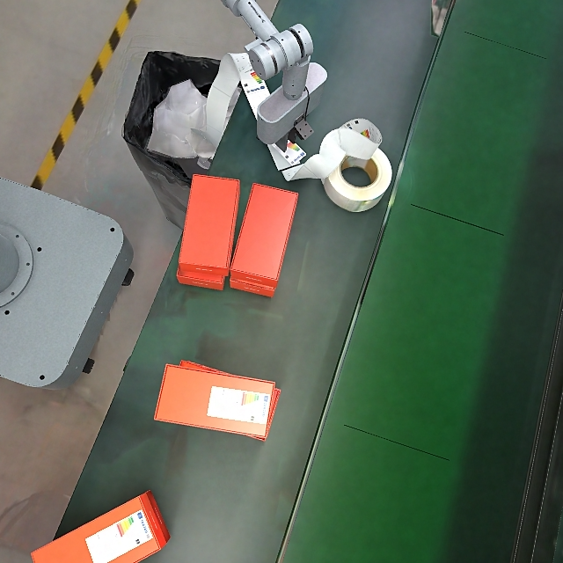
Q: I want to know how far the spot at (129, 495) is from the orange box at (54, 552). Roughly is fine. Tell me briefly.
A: approx 16 cm
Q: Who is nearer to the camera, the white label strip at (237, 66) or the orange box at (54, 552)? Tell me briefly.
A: the orange box
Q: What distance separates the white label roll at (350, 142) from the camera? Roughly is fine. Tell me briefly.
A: Approximately 105 cm.
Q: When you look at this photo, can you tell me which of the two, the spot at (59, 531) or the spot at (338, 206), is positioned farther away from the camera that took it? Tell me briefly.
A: The spot at (338, 206) is more distant.
